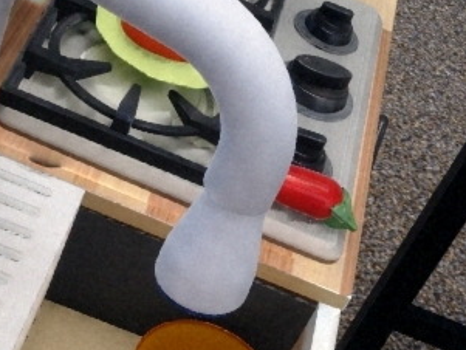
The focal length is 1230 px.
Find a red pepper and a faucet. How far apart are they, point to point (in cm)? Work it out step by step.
Red pepper: pixel (296, 189), depth ~ 69.9 cm
Faucet: pixel (259, 146), depth ~ 40.1 cm
Gap in the image plane ~ 1.5 cm
Depth gap = 69.9 - 40.1 = 29.8 cm
Distance = sqrt(gap in the image plane**2 + depth gap**2) = sqrt(1.5**2 + 29.8**2) = 29.8 cm
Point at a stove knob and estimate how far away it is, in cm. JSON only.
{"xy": [311, 85], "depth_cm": 79.3}
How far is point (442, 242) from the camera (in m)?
1.226
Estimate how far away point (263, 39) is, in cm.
39.3
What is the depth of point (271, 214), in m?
0.706
